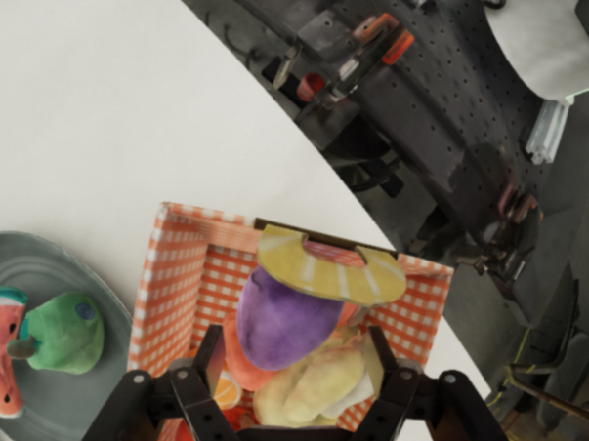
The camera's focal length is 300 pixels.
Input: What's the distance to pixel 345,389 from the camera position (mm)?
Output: Looks like 170 mm.
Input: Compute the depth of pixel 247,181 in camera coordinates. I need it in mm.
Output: It's about 244 mm away.
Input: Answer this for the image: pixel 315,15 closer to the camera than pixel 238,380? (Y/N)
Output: N
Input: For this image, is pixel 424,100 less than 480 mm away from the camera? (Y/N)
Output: Y
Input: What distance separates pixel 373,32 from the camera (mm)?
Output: Maybe 198 mm.
